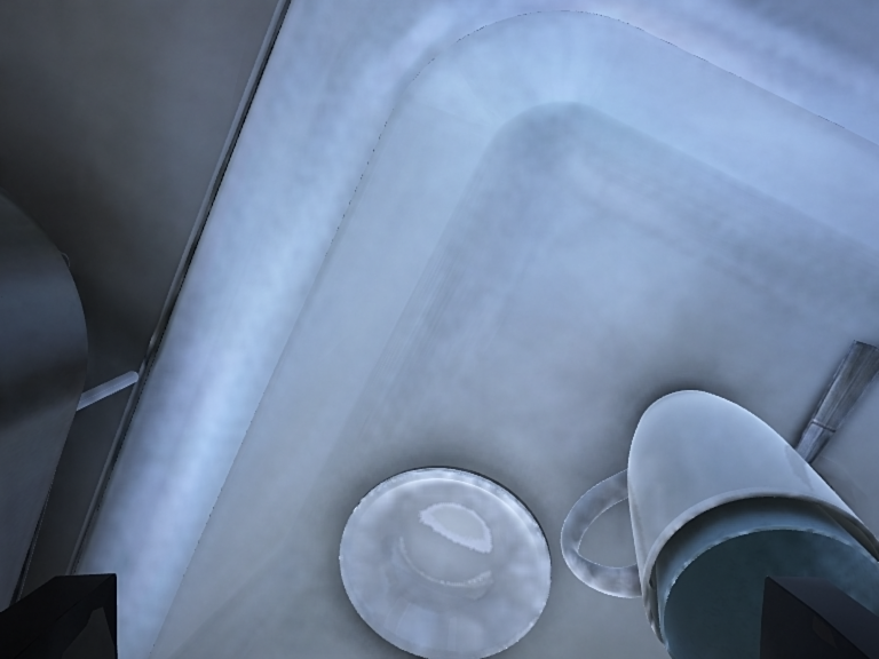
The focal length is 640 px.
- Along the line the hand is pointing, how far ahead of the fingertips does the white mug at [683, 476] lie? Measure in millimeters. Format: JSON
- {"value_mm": 192}
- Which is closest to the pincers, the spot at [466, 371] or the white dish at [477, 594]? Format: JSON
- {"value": "spot at [466, 371]"}
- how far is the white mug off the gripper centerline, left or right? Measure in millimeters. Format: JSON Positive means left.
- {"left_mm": -109}
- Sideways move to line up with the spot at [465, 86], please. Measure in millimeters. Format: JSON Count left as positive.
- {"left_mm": -10}
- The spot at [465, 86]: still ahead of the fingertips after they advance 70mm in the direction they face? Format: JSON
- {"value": true}
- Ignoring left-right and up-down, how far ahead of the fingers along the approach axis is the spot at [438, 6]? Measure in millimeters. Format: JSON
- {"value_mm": 104}
